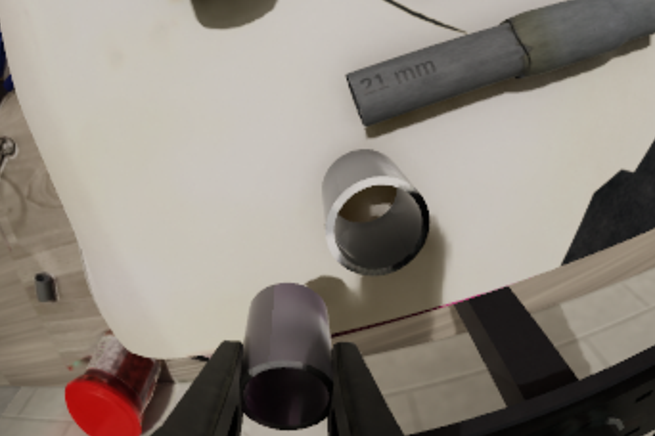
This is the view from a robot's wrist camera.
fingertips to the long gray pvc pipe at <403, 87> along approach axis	7.7 centimetres
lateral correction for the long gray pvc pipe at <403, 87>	right
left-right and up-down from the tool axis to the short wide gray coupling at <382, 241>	right: 3.3 centimetres; down: 1.3 centimetres
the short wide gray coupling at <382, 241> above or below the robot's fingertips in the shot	above
